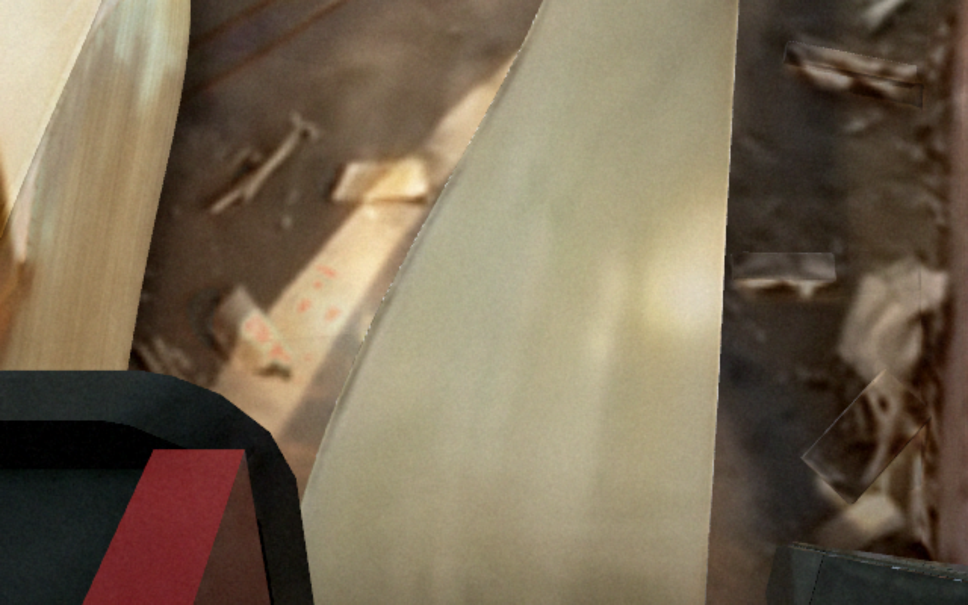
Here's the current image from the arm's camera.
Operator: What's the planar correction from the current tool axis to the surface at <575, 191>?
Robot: right: 0.6 inches / up: 1.6 inches
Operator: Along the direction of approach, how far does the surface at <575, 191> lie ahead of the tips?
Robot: 1.4 inches
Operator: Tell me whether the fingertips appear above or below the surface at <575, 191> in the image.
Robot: below
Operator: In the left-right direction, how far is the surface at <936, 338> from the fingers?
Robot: right: 3.6 inches
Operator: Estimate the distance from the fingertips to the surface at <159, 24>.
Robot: 4.7 inches
